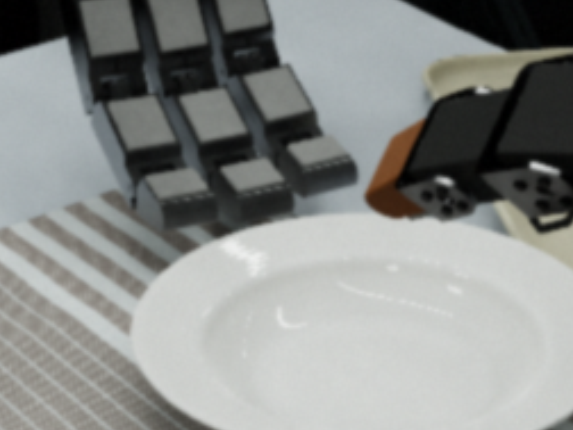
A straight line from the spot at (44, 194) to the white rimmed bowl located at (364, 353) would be 25.6 cm long.
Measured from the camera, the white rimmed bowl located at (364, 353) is 81.3 cm away.
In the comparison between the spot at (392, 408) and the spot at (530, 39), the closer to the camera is the spot at (392, 408).
